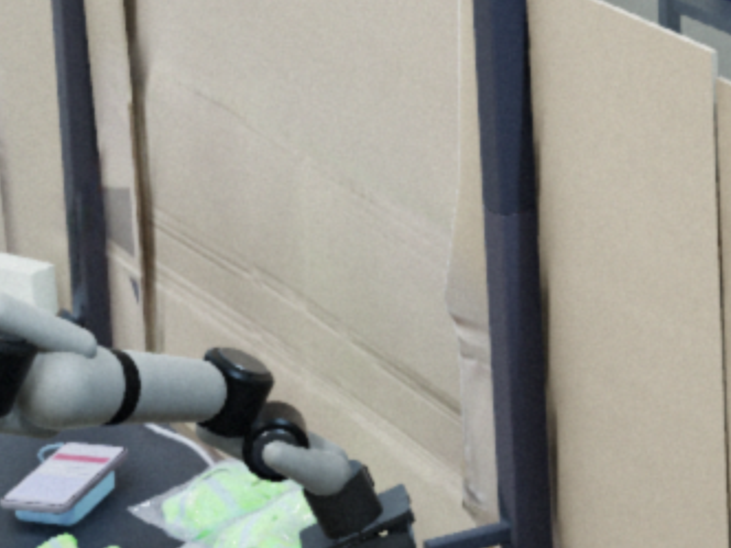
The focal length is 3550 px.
farther target (the phone near (49, 485), the surface at (454, 258)) = the phone near (49, 485)
camera depth of the brown cardboard sheet near (595, 163) = 2.79 m
sensor-to-surface at (602, 344) distance = 2.84 m
nearer of the surface at (179, 95) and the surface at (456, 91) = the surface at (456, 91)
depth reading for the surface at (256, 377) = 3.01 m
depth to the surface at (371, 42) = 3.27 m
range the surface at (456, 91) to the surface at (371, 42) = 0.19 m
measured depth of the surface at (183, 58) = 3.74 m
